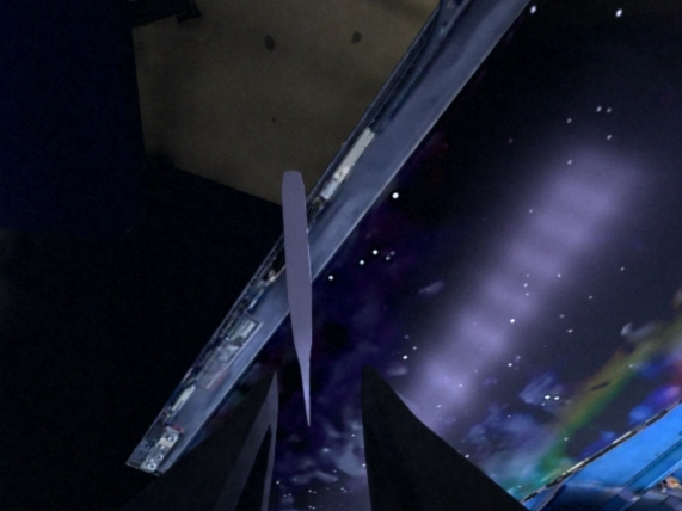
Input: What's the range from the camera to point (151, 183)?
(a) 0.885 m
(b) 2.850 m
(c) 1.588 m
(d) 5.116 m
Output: (a)
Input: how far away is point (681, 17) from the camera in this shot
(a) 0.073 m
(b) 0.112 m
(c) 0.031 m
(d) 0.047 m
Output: (b)
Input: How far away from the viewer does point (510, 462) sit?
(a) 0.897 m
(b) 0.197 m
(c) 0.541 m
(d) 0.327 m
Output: (b)
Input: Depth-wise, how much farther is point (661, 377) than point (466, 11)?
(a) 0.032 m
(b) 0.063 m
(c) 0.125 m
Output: (b)
